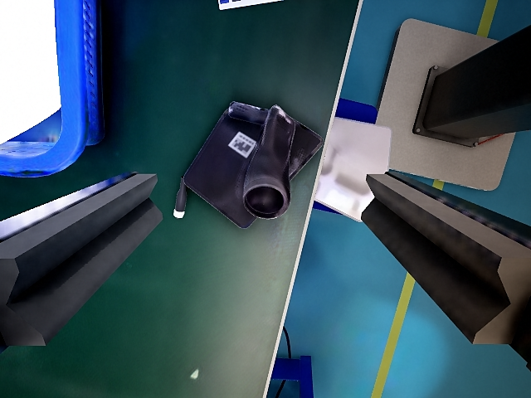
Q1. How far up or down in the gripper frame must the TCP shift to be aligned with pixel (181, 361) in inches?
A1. Down: 9.1 inches

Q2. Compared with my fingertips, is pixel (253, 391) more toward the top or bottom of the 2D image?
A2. Bottom

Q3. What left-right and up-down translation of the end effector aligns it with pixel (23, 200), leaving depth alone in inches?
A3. Left: 9.7 inches / down: 2.1 inches

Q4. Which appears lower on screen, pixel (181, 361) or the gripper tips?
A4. Pixel (181, 361)

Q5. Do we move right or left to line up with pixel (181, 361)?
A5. Left

